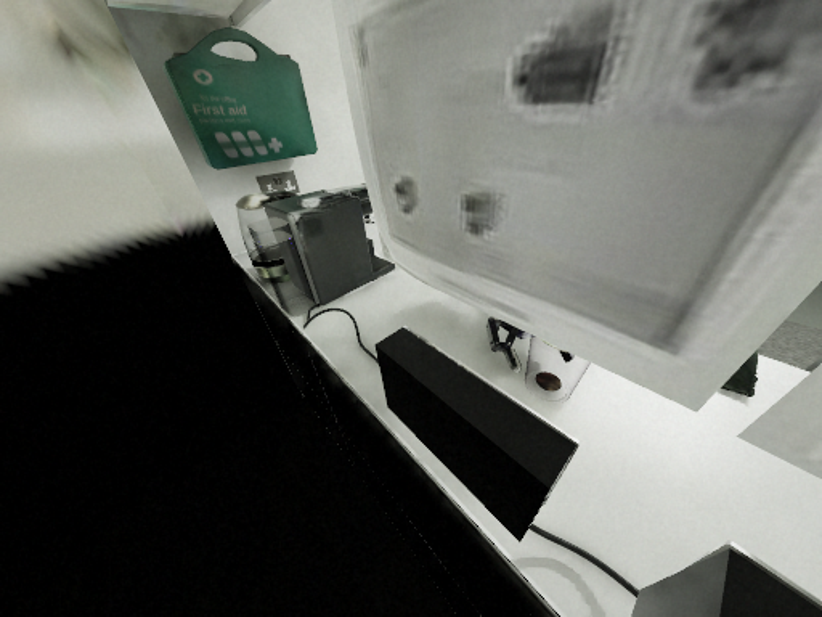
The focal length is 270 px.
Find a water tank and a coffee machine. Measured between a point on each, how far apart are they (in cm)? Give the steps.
Water tank: at (275, 241), depth ≈ 57.6 cm
Coffee machine: at (339, 216), depth ≈ 64.5 cm
Offset across the image ≈ 14.3 cm
Depth offset = 64.5 - 57.6 = 6.9 cm
Straight-line distance = sqrt(offset across the image^2 + depth offset^2) = sqrt(14.3^2 + 6.9^2) = 15.9 cm
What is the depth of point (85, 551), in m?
1.056
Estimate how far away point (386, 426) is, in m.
0.428
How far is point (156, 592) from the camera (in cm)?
94.9
